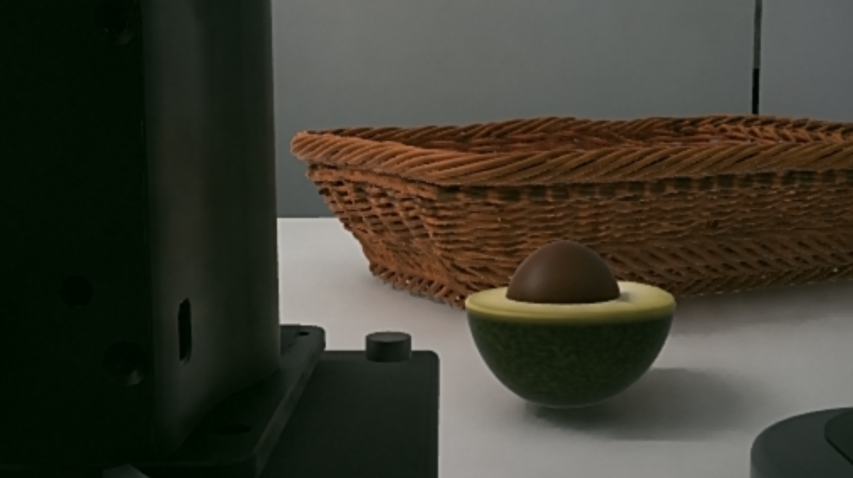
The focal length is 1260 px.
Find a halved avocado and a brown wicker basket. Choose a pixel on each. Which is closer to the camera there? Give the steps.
Halved avocado: at (526, 326), depth ≈ 36.4 cm
Brown wicker basket: at (711, 205), depth ≈ 56.3 cm
Compare the depths: 36.4 < 56.3
Closer to the camera: halved avocado
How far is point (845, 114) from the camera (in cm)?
101.7
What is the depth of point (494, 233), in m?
0.507
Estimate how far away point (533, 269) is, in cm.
38.5
